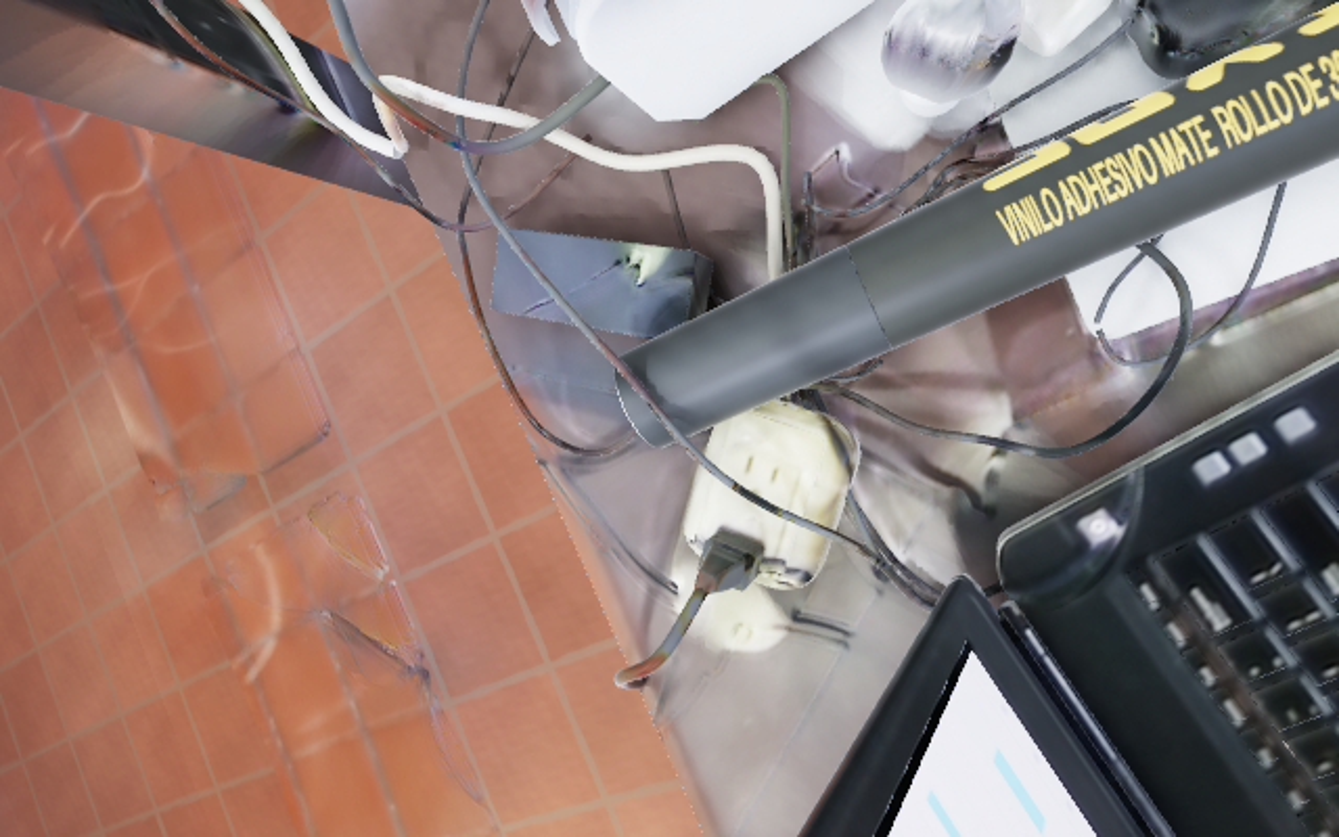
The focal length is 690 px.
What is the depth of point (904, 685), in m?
0.225
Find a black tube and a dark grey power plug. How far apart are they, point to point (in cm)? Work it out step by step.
Black tube: at (1061, 193), depth ≈ 24.7 cm
Dark grey power plug: at (727, 566), depth ≈ 29.8 cm
Gap in the image plane ≈ 18.5 cm
Depth gap = 29.8 - 24.7 = 5.1 cm
Total distance = √(gap in the image plane² + depth gap²) = √(18.5² + 5.1²) = 19.2 cm
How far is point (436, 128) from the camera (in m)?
0.322
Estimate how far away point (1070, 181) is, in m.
0.246
